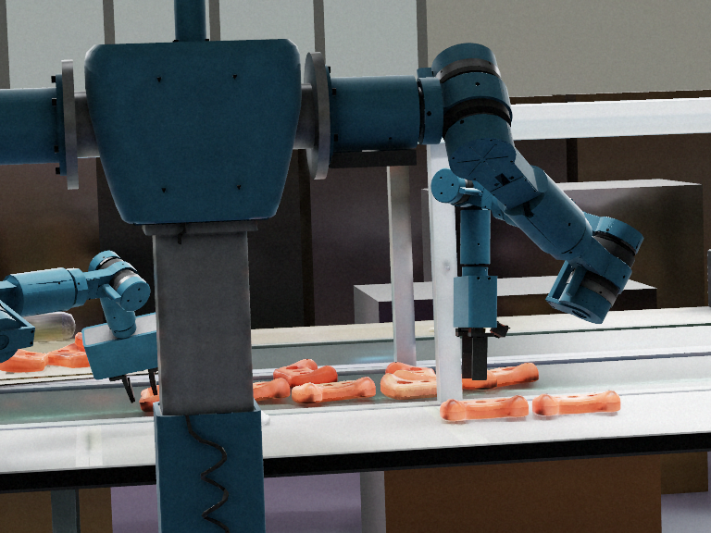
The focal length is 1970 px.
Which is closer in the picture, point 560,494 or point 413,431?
point 413,431

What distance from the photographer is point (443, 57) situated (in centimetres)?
276.8

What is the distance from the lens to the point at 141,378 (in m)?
3.749

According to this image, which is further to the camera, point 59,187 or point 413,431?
point 59,187

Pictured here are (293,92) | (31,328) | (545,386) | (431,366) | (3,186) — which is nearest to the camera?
(293,92)

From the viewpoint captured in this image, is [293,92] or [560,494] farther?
[560,494]

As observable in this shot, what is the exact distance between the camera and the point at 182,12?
2.669 m

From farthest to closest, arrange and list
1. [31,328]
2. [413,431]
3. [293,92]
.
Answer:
[413,431]
[31,328]
[293,92]

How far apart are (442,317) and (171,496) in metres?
0.810

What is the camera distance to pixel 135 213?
261.7 cm

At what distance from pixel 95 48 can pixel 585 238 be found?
77.1cm

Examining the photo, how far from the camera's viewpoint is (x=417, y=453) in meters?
2.935

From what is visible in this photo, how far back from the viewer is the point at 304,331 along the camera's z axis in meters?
4.453

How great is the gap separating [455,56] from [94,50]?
0.506 meters

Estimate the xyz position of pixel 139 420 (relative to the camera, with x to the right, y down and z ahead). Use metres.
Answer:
(-0.359, 0.256, 3.275)

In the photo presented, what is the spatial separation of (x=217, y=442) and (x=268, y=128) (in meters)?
0.432

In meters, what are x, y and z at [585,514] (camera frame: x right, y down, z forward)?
(0.590, 0.637, 5.060)

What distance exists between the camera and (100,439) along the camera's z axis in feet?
10.216

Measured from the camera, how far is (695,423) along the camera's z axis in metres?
3.076

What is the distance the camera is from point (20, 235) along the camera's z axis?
189.07 inches

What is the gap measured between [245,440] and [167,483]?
121 mm

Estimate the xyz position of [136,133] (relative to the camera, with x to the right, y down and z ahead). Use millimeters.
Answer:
(-288, -175, 2597)

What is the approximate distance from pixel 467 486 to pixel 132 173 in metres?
2.566
